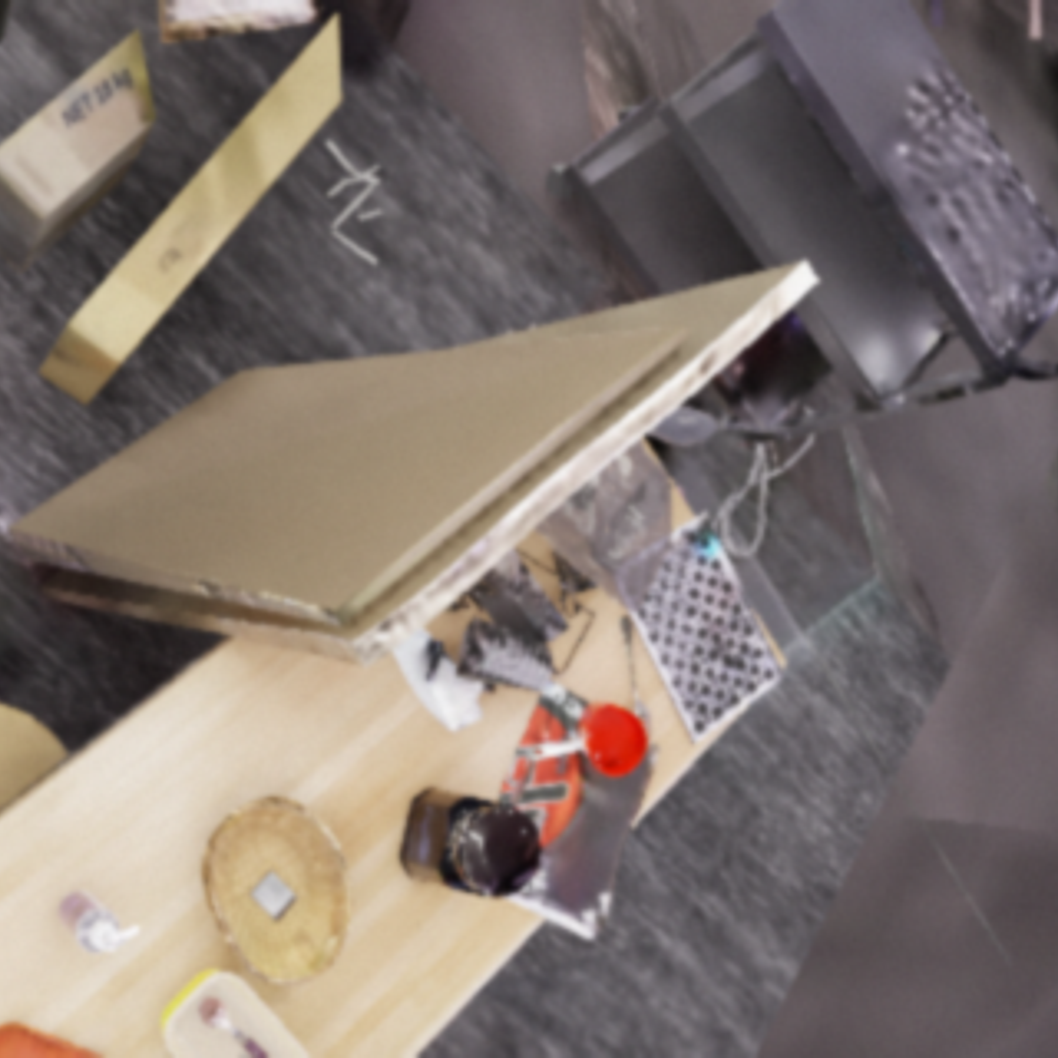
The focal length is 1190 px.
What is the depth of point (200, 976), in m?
1.454
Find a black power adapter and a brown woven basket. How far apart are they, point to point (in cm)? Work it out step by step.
Black power adapter: pixel (504, 649), depth ≈ 164.7 cm
Brown woven basket: pixel (266, 821), depth ≈ 150.4 cm
Gap across the image ≈ 37.1 cm
Depth gap = 164.7 - 150.4 = 14.3 cm
Distance = sqrt(gap across the image^2 + depth gap^2) = sqrt(37.1^2 + 14.3^2) = 39.8 cm
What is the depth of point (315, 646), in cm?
130.7
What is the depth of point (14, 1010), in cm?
138.3
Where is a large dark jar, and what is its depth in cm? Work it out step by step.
Position in the image: (467, 831)
Opposite edges: (465, 892), (486, 800)
Span in pixels = sqrt((486 - 465)^2 + (892 - 800)^2) = 94 px
Physical span ≈ 11.6 cm
Depth = focal length * physical span / span in pixels = 1190 * 11.6 / 94 = 146.9 cm
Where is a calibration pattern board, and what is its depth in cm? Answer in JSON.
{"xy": [735, 659], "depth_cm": 189.3}
